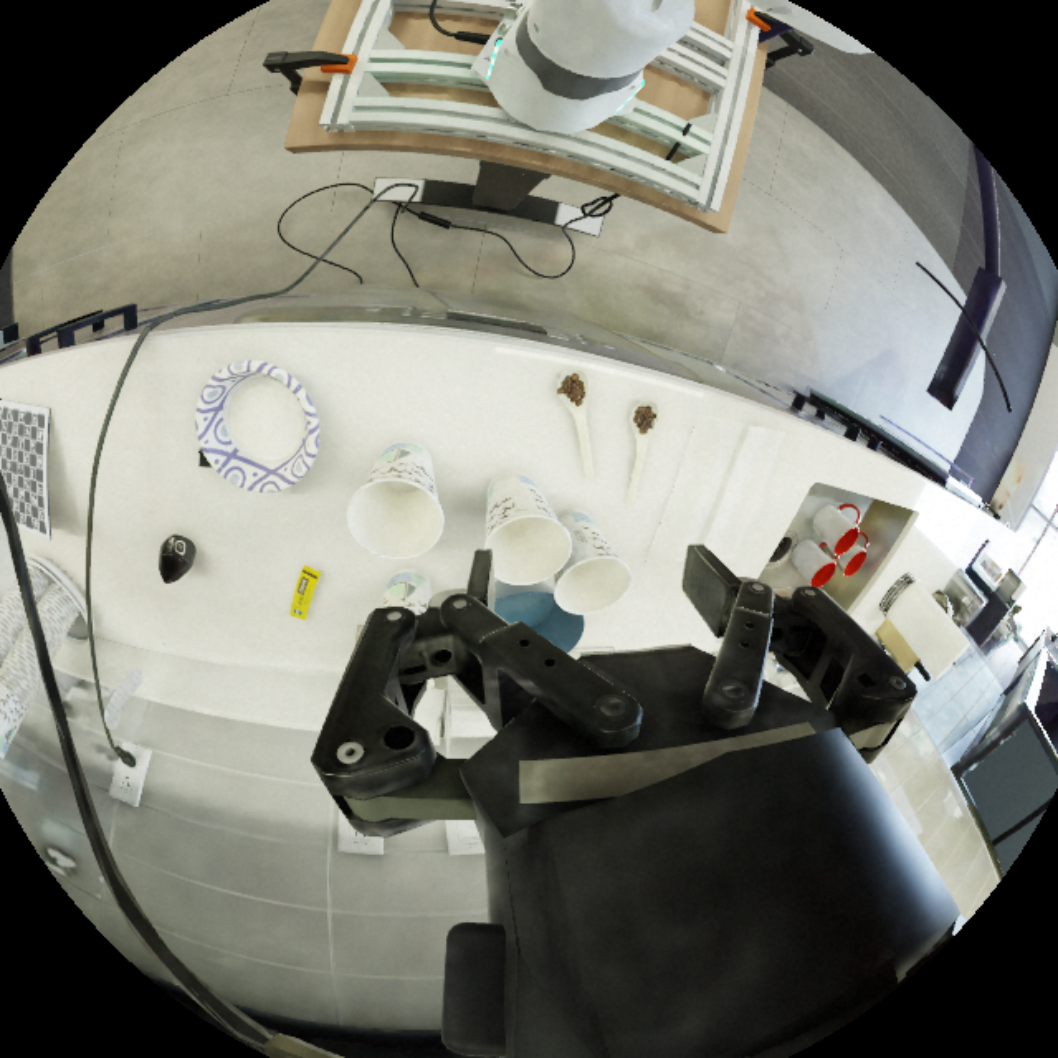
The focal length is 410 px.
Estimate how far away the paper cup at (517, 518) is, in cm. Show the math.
Actual size ≈ 13.1 cm
Edge pixels: (500, 474), (542, 581)
Size in the image = √((542 − 500)² + (581 − 474)²) = 115 px
Depth = focal length × actual size ÷ size in the image = 410 × 13.1 ÷ 115 = 46.7 cm
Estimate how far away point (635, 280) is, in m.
1.095
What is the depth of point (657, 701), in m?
0.078
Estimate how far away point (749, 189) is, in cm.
90.2
